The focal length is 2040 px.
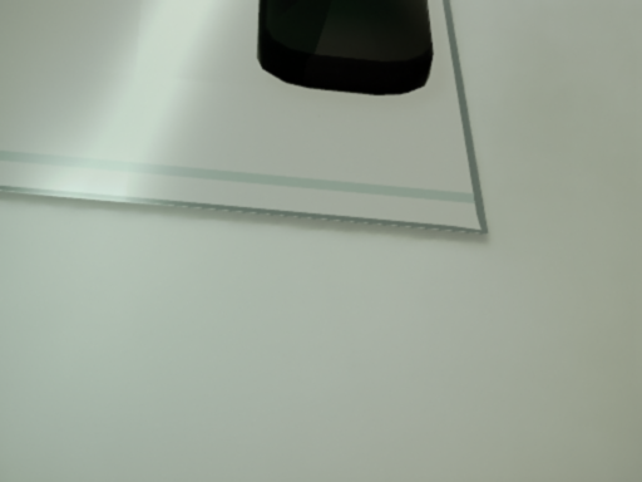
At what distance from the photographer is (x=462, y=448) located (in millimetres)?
408

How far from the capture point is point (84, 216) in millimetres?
462

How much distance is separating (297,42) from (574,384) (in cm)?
13.2

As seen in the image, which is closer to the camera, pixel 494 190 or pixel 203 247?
pixel 203 247

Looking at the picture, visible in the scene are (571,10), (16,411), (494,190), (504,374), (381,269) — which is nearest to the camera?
(16,411)

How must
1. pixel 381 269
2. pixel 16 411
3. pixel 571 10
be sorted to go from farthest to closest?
pixel 571 10 → pixel 381 269 → pixel 16 411

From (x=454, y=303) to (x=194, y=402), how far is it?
7.1cm

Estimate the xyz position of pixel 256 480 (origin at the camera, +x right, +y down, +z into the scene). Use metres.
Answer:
(-0.012, 0.046, 0.392)

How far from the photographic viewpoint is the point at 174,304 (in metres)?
0.438

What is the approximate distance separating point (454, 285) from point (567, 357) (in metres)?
0.033

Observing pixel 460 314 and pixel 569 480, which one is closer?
pixel 569 480

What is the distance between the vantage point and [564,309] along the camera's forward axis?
17.88 inches

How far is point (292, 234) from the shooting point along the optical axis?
46.7 centimetres

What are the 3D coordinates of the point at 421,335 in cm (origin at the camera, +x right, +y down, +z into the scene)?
(2.2, 2.0, 43.9)

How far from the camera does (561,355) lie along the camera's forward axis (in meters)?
0.439

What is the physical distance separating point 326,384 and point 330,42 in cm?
12.7

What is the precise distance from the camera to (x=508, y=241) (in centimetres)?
47.5

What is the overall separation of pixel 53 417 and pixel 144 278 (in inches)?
2.10

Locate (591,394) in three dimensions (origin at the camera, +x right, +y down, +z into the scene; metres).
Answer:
(0.057, 0.032, 0.429)

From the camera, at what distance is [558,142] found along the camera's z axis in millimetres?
517

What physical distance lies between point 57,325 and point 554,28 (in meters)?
0.204

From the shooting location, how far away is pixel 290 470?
0.396 metres

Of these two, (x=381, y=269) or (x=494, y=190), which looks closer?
(x=381, y=269)
